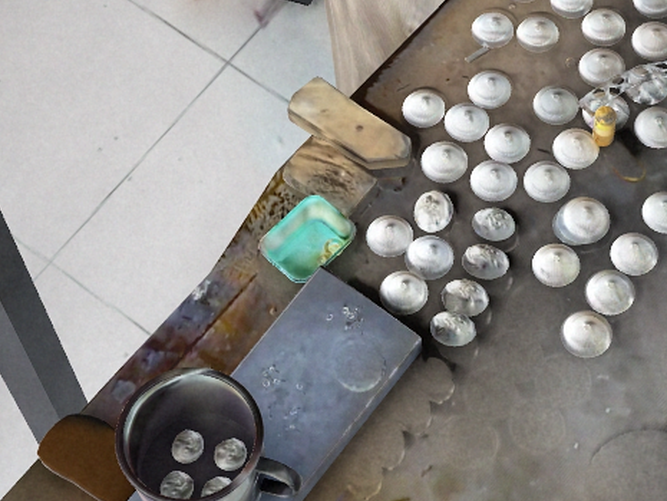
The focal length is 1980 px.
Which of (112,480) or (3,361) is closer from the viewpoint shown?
(112,480)

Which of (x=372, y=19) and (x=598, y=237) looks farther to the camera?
(x=372, y=19)

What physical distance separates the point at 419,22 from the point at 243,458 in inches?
29.98

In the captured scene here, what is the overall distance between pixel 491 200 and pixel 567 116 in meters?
0.076

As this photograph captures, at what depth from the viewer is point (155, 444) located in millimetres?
1151

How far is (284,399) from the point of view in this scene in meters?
1.161

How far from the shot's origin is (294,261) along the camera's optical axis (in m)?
1.216

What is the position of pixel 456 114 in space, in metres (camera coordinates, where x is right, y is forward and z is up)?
(0.078, 1.251, 0.086)

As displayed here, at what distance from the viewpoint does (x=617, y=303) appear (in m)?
1.189

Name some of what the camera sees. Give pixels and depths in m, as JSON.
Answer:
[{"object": "streaked wooden block", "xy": [319, 172], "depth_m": 1.238}, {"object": "green tray", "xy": [304, 228], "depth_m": 1.226}, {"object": "dark grey mug", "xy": [224, 398], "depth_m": 1.127}]

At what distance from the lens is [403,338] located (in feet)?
3.851

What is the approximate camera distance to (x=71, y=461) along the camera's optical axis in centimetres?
115.8

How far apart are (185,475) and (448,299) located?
0.629ft

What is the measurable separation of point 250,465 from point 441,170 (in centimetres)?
25.6

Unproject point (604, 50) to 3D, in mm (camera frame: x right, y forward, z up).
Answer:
(174, 1268, 128)

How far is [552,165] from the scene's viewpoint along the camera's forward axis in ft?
4.049

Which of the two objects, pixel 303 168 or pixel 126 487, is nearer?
pixel 126 487

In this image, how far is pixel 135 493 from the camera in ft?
3.746
